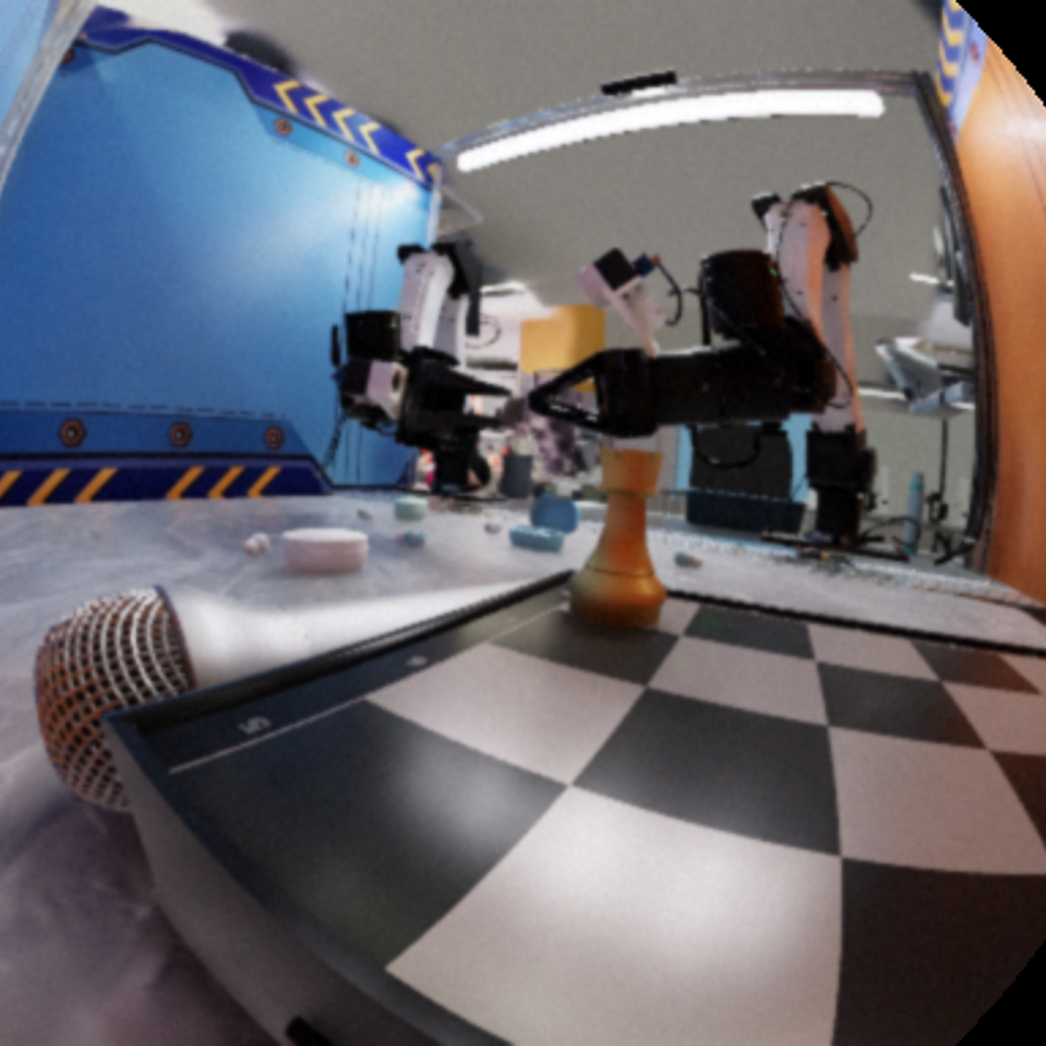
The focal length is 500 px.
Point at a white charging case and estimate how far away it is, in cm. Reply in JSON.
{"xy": [336, 557], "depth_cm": 31.5}
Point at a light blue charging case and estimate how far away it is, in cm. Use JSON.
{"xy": [559, 521], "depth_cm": 50.2}
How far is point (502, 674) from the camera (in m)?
0.087
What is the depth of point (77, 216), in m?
0.530
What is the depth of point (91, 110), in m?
0.473
